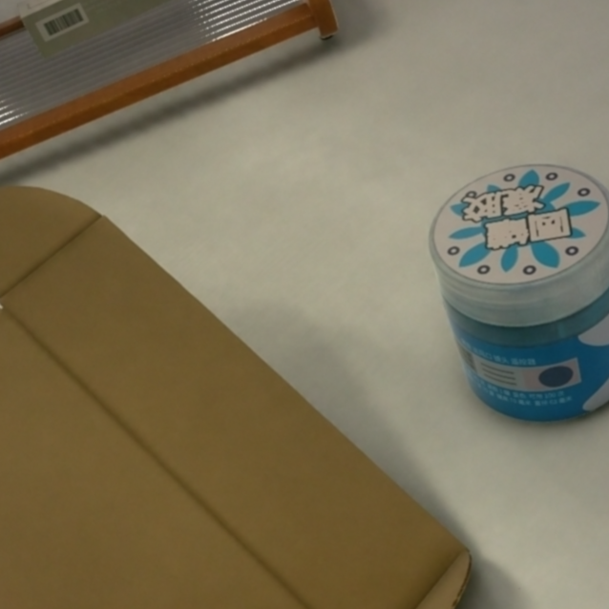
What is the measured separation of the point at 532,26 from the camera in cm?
54.1

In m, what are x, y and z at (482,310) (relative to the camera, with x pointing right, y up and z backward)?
(0.058, -0.002, -0.321)

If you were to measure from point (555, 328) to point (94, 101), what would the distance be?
0.350m

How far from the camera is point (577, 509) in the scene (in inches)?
12.91

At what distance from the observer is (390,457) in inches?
14.43

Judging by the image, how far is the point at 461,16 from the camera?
1.876ft

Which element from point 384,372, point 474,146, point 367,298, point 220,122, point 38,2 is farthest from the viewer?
point 38,2

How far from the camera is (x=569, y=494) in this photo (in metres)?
0.333

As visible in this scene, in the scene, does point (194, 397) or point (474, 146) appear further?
point (474, 146)

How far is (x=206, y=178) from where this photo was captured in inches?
21.06

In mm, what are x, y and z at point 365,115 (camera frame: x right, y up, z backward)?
(33, 103, -531)

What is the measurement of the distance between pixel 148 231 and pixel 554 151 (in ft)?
0.690

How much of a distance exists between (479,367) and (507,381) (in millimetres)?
11

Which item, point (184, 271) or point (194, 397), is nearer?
point (194, 397)

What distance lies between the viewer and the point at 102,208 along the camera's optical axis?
21.47 inches

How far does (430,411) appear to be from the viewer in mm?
376

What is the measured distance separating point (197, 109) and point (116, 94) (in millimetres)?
49
